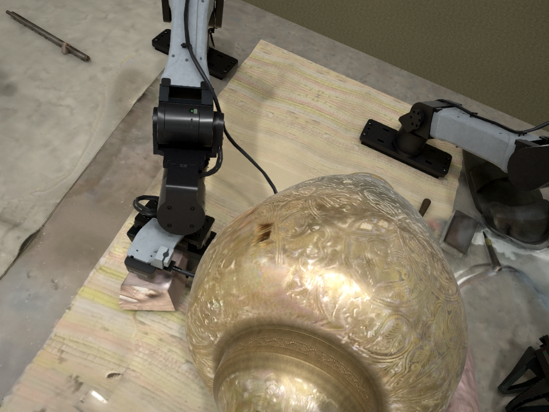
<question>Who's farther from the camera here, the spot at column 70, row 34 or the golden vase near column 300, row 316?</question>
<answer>the spot at column 70, row 34</answer>
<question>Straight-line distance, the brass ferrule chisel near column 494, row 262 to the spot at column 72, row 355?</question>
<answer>732 millimeters</answer>
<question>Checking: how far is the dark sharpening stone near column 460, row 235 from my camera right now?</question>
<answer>842 millimeters</answer>
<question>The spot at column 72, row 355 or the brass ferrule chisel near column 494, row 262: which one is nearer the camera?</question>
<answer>the spot at column 72, row 355</answer>
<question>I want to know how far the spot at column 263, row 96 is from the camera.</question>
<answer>1009 millimeters</answer>
